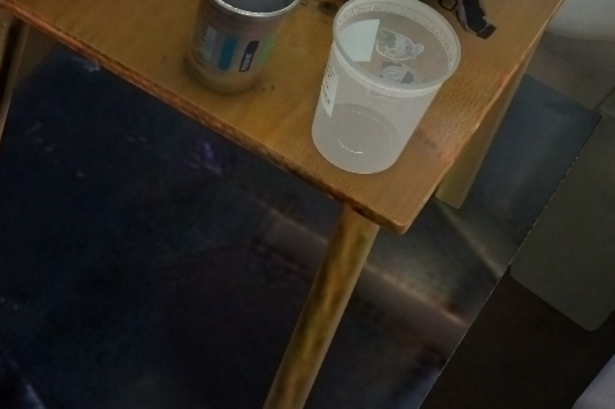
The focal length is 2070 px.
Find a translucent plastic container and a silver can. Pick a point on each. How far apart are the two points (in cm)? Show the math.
Translucent plastic container: at (373, 98), depth ≈ 182.7 cm
Silver can: at (231, 46), depth ≈ 189.3 cm
Difference across the image ≈ 13.3 cm
Depth difference = 189.3 - 182.7 = 6.6 cm
Straight-line distance = sqrt(difference across the image^2 + depth difference^2) = sqrt(13.3^2 + 6.6^2) = 14.8 cm
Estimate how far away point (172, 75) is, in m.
1.949
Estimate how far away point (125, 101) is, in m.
2.650
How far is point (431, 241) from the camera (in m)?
2.599
